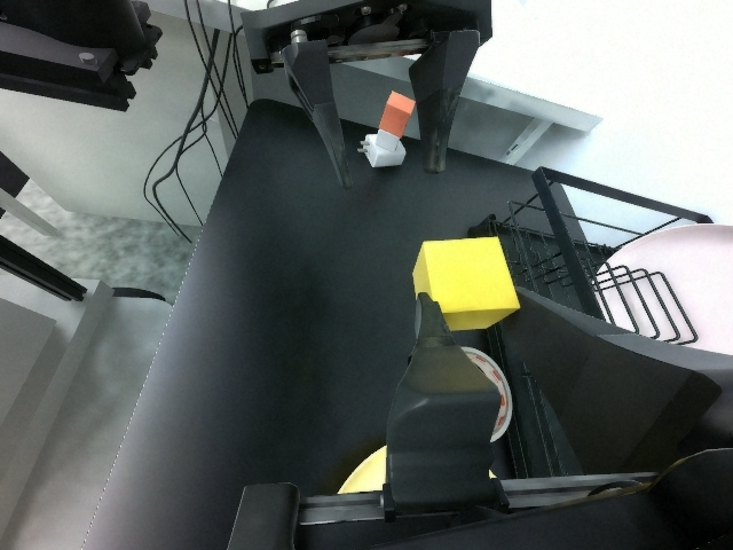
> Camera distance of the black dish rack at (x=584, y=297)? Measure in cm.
22.6 centimetres
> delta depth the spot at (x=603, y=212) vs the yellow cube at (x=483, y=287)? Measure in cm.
39.6 centimetres
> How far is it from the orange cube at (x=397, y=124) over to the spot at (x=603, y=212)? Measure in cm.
44.3 centimetres
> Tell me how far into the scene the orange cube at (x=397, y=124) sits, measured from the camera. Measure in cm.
35.8 centimetres
